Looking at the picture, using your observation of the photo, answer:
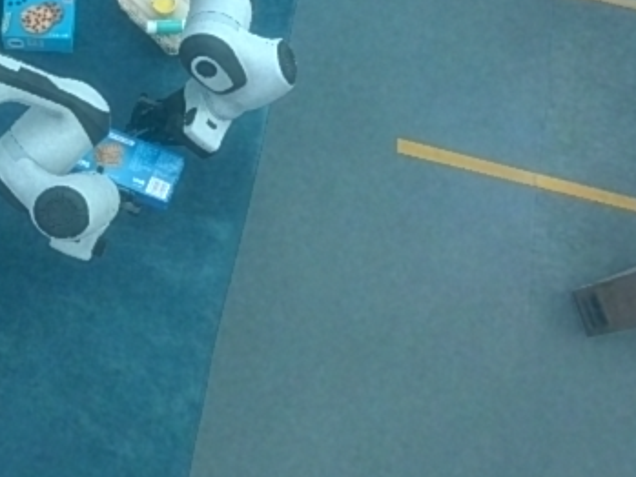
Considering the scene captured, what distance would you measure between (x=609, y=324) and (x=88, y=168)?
163.6cm

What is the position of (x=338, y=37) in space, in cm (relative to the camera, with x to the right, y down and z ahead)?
(6.1, -68.9, 230.7)

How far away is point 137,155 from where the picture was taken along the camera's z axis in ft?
3.733

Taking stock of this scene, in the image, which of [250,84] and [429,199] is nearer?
[250,84]

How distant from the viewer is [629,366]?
226.2cm

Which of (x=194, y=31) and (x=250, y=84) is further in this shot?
(x=250, y=84)

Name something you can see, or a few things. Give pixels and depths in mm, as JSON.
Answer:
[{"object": "light blue cookie box", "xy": [31, 17], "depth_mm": 1221}, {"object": "tall rectangular box", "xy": [620, 295], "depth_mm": 2088}]

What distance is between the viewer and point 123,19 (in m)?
1.328

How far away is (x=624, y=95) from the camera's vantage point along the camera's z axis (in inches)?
100.23

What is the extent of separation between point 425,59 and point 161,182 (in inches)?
58.34

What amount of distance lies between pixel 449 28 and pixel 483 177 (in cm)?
55.7

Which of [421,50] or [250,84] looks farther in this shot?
[421,50]

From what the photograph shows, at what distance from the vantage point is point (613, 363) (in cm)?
225.0

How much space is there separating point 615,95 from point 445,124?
0.649m

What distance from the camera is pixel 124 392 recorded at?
114.8 centimetres

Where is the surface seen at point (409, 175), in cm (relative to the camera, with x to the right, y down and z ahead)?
(27.9, -20.7, 223.7)

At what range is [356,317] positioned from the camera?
2063 mm

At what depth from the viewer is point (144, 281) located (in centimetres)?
120.5
